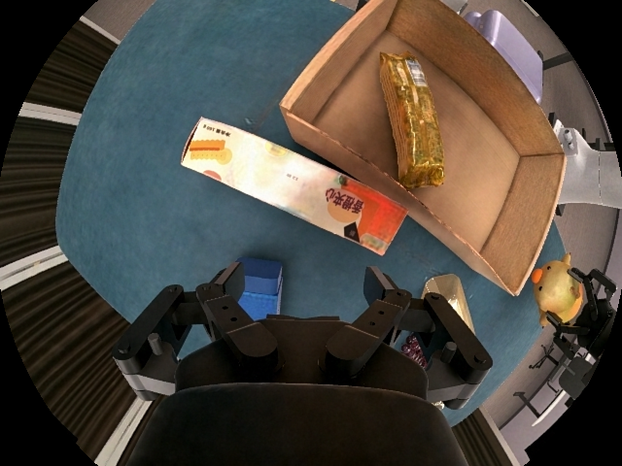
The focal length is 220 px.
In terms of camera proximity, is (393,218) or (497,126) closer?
(393,218)

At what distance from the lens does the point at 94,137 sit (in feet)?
0.777

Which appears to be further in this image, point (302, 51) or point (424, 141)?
point (302, 51)

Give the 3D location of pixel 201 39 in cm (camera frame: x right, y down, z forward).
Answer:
(-17.5, -31.0, 21.8)

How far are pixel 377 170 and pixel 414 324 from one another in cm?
11.8

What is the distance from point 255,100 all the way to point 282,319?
276 mm

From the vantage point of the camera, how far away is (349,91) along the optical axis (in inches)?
9.64

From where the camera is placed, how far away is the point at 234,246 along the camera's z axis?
28.6 centimetres

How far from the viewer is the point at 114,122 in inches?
9.29

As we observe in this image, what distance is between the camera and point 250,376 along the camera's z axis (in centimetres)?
5.3

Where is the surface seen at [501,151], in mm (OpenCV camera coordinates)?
(339, -144, 262)

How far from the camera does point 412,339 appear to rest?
0.307 metres

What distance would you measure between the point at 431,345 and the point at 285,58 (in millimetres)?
346

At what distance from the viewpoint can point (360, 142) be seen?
0.260m

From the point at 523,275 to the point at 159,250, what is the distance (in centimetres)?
53.8

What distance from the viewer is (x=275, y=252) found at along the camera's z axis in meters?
0.290

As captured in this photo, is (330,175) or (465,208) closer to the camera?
(330,175)
